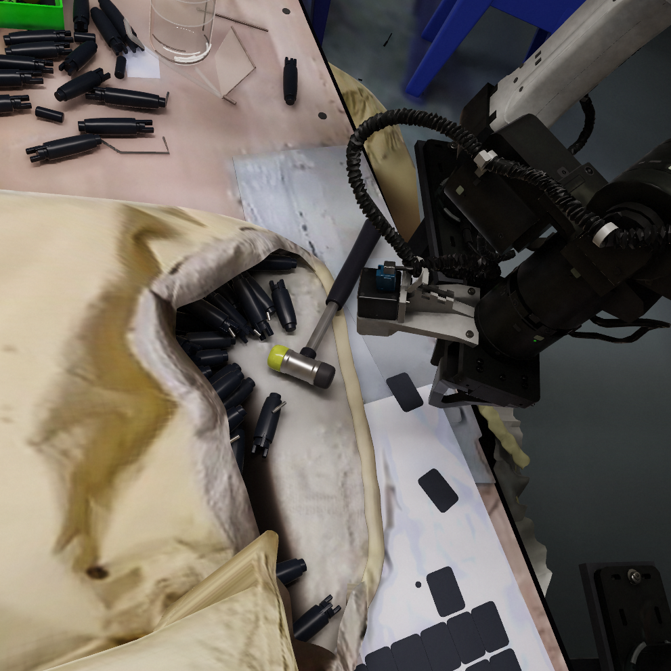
### Say whether point (x=221, y=507) is located less than 0.8 m from the camera that shot this.
yes

### what is distance of point (x=225, y=500) to the camera
Answer in a sentence.
In camera coordinates, point (x=225, y=500) has a depth of 0.459 m.

### Depth order question: does point (x=238, y=244) come after point (x=487, y=209) going away from the camera?
yes

### For my depth test, please say which of point (x=310, y=624) and point (x=657, y=184) is the farther object. Answer in a sentence.
Comparing point (x=310, y=624) with point (x=657, y=184), the object at greater depth is point (x=310, y=624).

### Please tell me the depth of point (x=197, y=177) as seen from the camera. Answer in a sentence.
Point (x=197, y=177) is at a depth of 0.705 m.

